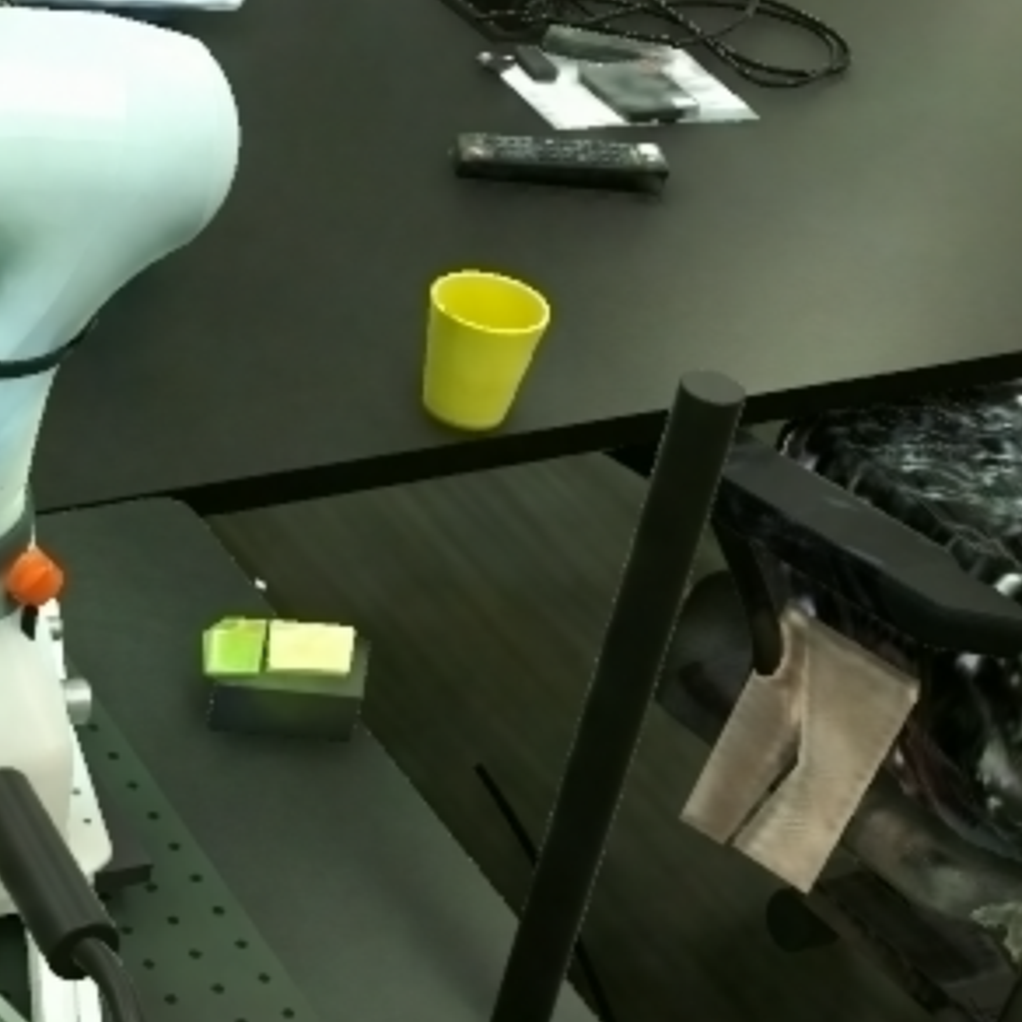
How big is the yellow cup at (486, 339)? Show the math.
Physical span ≈ 10.7 cm
Opposite edges: (478, 430), (492, 273)
Span in the image = √((492 − 478)² + (430 − 273)²) = 158 px
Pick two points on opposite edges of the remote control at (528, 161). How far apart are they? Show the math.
Physical span ≈ 17.1 cm
Opposite edges: (452, 157), (667, 170)
Span in the image = √((667 − 452)² + (170 − 157)²) = 215 px
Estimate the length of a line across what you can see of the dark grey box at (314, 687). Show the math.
Physical span ≈ 6.8 cm
Opposite edges: (240, 679), (363, 693)
Span in the image = √((363 − 240)² + (693 − 679)²) = 124 px
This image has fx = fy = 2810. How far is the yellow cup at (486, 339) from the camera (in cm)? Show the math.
Depth = focal length × physical span ÷ span in the image = 2810 × 10.7 ÷ 158 = 190.3 cm
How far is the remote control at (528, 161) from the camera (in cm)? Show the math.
Depth = focal length × physical span ÷ span in the image = 2810 × 17.1 ÷ 215 = 223.5 cm
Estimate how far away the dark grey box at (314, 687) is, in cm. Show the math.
Depth = focal length × physical span ÷ span in the image = 2810 × 6.8 ÷ 124 = 154.1 cm
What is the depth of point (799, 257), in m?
2.15
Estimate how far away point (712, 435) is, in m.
1.16
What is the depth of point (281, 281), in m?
2.00
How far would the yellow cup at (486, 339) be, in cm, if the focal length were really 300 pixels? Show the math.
Depth = focal length × physical span ÷ span in the image = 300 × 10.7 ÷ 158 = 20.3 cm
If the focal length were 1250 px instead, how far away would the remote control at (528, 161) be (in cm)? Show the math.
Depth = focal length × physical span ÷ span in the image = 1250 × 17.1 ÷ 215 = 99.4 cm
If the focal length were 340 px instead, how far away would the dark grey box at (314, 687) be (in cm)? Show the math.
Depth = focal length × physical span ÷ span in the image = 340 × 6.8 ÷ 124 = 18.6 cm
